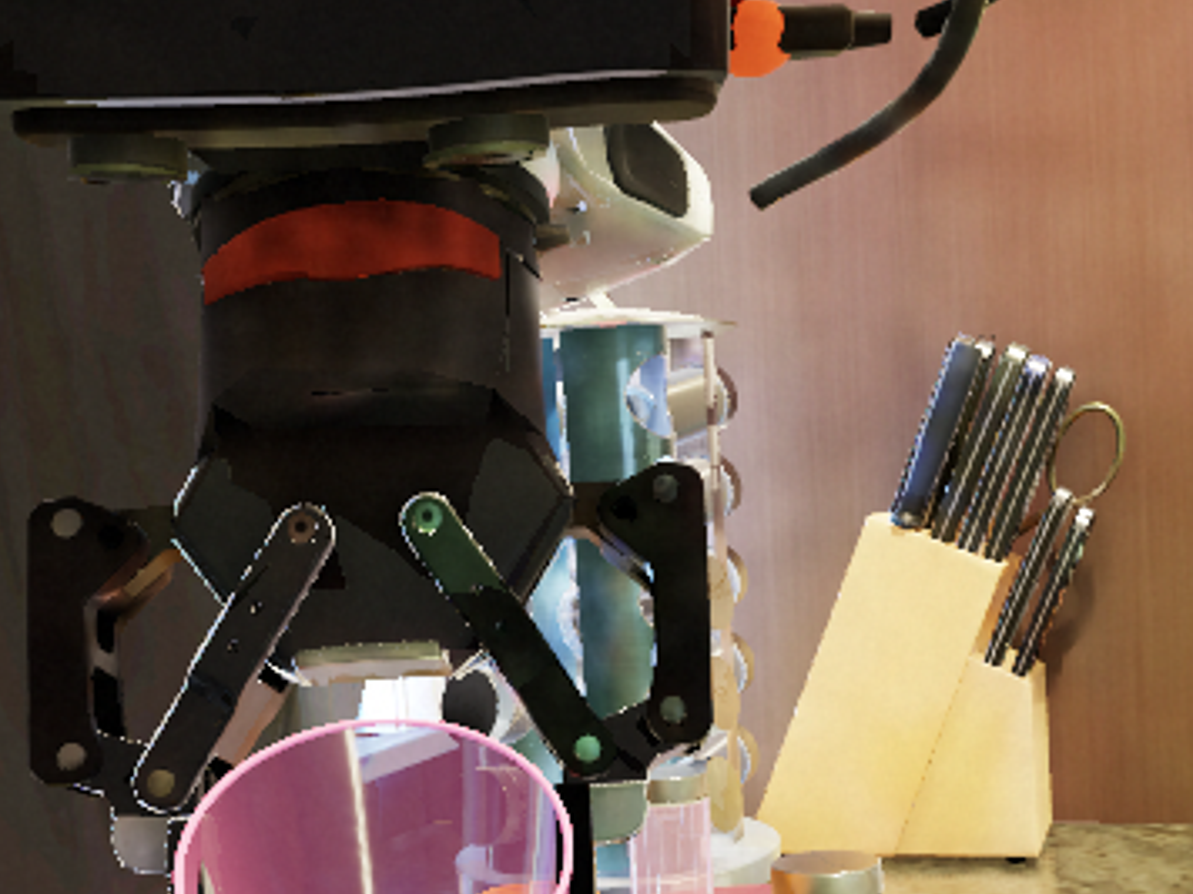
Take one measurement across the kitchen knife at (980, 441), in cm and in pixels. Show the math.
Physical span ≈ 12.7 cm
Edges: (940, 542), (1020, 345)
Span in the image = sqrt((1020 - 940)^2 + (542 - 345)^2) = 213 px
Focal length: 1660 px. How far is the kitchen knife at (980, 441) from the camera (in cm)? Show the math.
Distance from the camera = focal length * physical span / span in the image = 1660 * 12.7 / 213 = 99.0 cm
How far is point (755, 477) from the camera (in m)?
1.17
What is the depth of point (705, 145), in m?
1.17
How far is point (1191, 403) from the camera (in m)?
1.09
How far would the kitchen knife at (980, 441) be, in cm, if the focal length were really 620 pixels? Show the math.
Distance from the camera = focal length * physical span / span in the image = 620 * 12.7 / 213 = 37.0 cm
